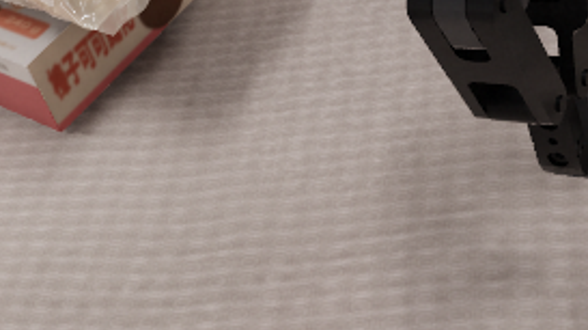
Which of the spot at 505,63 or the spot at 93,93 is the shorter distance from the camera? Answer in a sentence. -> Between the spot at 505,63 and the spot at 93,93, the one more in the foreground is the spot at 505,63.
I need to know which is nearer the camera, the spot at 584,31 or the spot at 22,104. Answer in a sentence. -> For the spot at 584,31 versus the spot at 22,104, closer to the camera is the spot at 584,31.
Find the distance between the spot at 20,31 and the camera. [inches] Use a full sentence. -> The camera's distance to the spot at 20,31 comes out to 18.3 inches.
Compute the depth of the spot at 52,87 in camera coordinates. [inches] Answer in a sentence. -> The range from the camera to the spot at 52,87 is 18.2 inches.
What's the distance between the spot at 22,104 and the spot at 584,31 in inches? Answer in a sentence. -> Taking depth into account, the spot at 22,104 and the spot at 584,31 are 10.2 inches apart.
